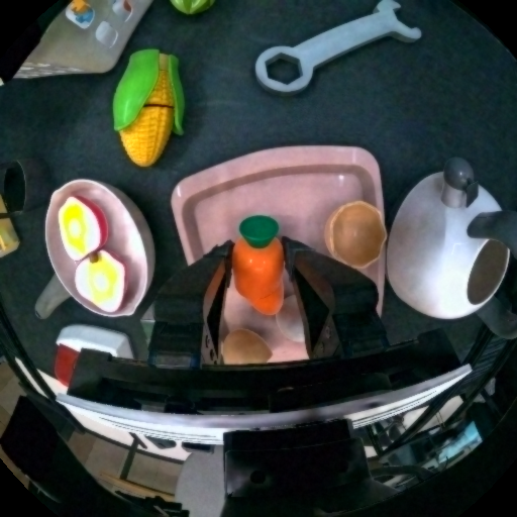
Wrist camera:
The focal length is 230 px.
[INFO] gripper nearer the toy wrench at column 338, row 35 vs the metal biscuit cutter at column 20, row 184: the toy wrench
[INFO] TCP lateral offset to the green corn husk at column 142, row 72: left 6.5 cm
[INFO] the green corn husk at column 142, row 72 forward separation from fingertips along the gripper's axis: 1.8 cm
